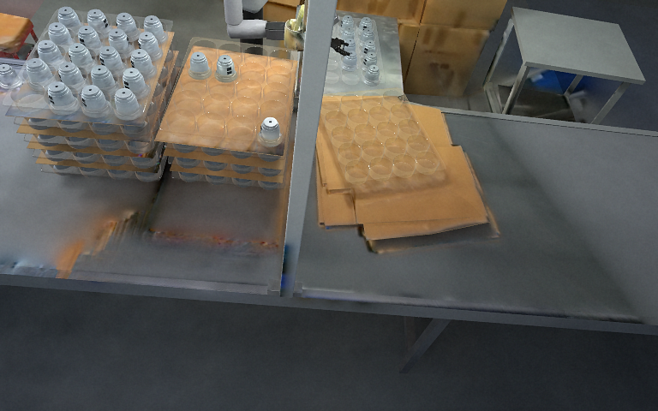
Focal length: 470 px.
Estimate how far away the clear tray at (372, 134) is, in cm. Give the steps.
Actual size ≈ 44.4 cm
Endpoints: (330, 141), (424, 127)
Size in the image = √((424 − 330)² + (141 − 127)²) = 95 px
Depth = focal length × actual size / size in the image = 470 × 44.4 / 95 = 219.7 cm
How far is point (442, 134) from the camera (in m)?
2.23
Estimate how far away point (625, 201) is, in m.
2.12
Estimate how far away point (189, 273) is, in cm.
166.0
